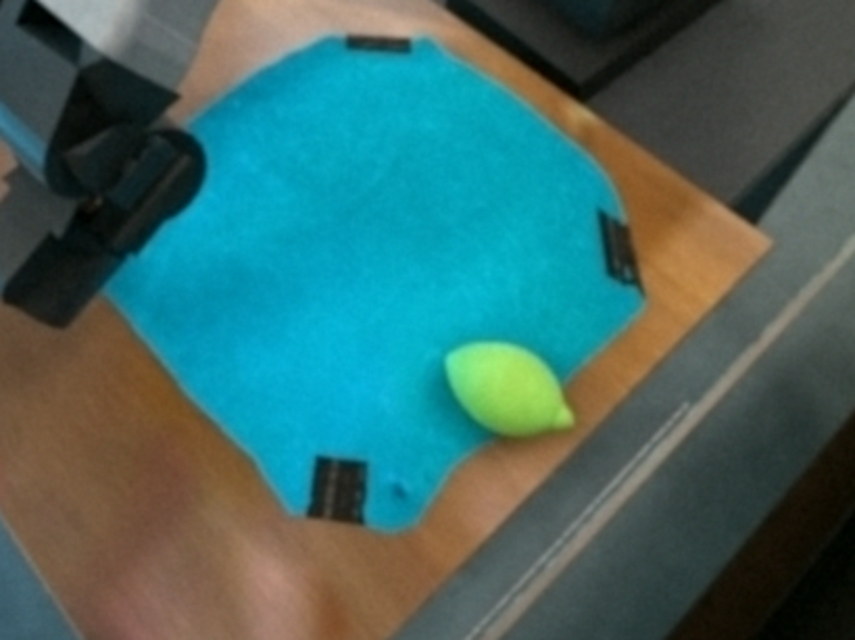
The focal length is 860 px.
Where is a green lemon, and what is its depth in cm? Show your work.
Location: (522, 403)
Edge pixels: (452, 389), (558, 389)
Size in pixels = 558 - 452 = 106 px
Actual size ≈ 5.7 cm
Depth = focal length · actual size / size in pixels = 860 · 5.7 / 106 = 46.2 cm
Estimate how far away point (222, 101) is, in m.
0.636
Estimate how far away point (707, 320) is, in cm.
134.0
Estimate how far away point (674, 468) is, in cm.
121.8
